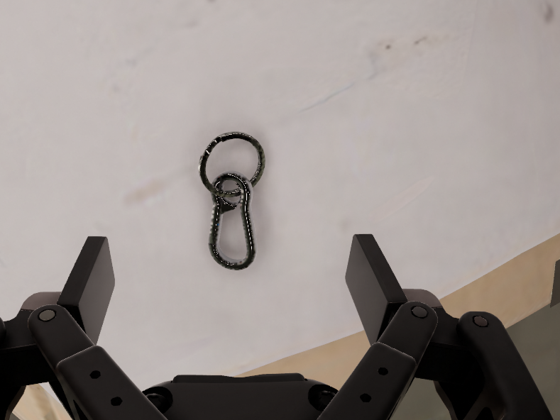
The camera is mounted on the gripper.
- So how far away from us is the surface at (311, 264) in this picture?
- Around 21.4 cm.
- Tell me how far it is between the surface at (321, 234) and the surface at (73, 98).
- roughly 13.1 cm
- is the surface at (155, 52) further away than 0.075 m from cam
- yes
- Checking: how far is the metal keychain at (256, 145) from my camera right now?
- I'd say 17.7 cm.
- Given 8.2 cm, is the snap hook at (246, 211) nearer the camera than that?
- no
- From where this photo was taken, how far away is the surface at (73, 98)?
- Close to 16.3 cm.
